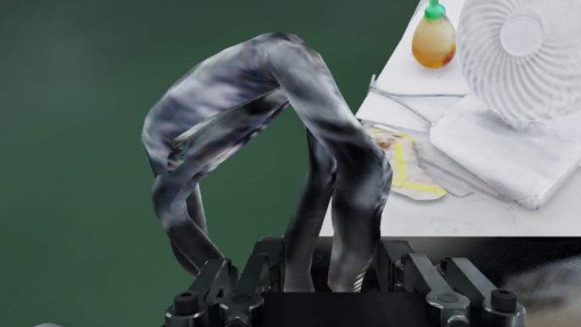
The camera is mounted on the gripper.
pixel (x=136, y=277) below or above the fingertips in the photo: Below
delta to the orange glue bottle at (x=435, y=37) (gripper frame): Right: 15.3 centimetres, up: 14.8 centimetres, forward: 39.1 centimetres
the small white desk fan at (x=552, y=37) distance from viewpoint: 40.5 centimetres
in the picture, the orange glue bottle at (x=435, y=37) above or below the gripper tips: Above
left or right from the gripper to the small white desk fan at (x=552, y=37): Right
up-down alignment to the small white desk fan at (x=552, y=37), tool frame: Up: 12.1 centimetres
